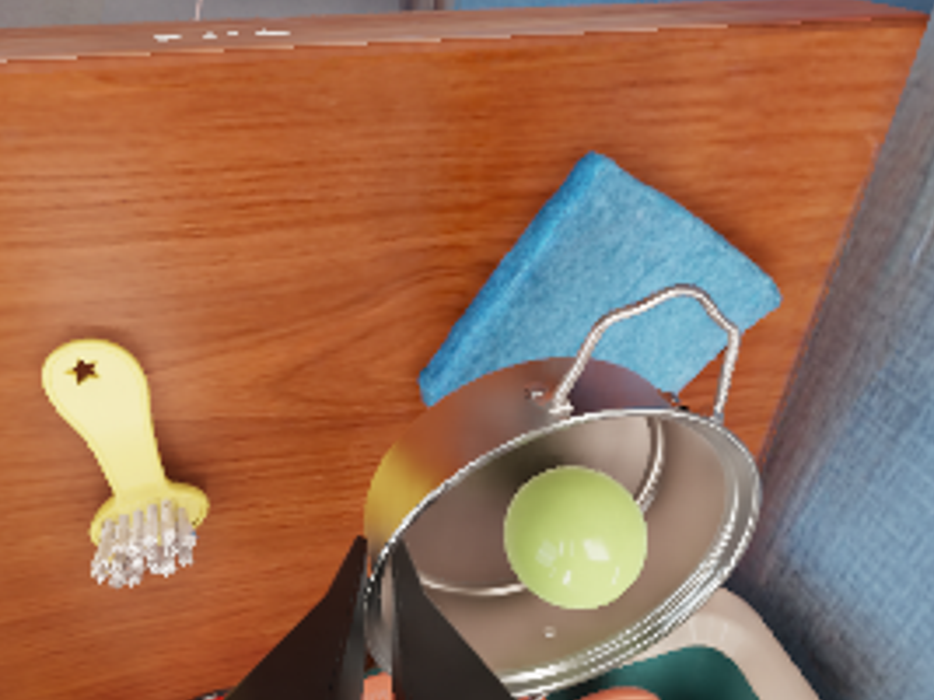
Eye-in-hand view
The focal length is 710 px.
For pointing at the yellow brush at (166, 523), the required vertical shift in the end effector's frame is down.
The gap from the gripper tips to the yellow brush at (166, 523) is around 10.2 cm.
